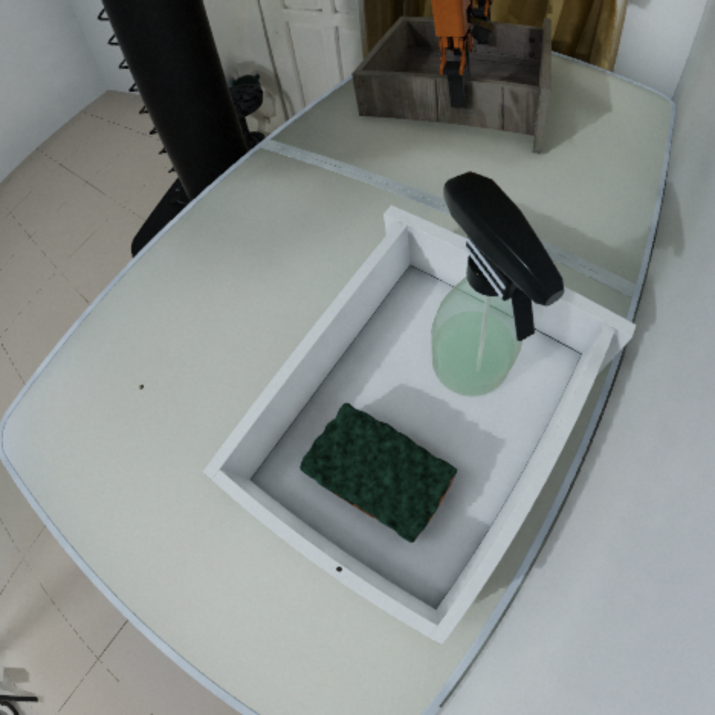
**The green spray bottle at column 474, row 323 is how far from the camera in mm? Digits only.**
287

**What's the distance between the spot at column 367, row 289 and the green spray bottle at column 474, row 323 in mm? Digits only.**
132

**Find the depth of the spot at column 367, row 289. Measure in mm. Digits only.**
392

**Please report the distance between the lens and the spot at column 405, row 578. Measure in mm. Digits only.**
335

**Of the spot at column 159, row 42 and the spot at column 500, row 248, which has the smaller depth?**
spot at column 500, row 248

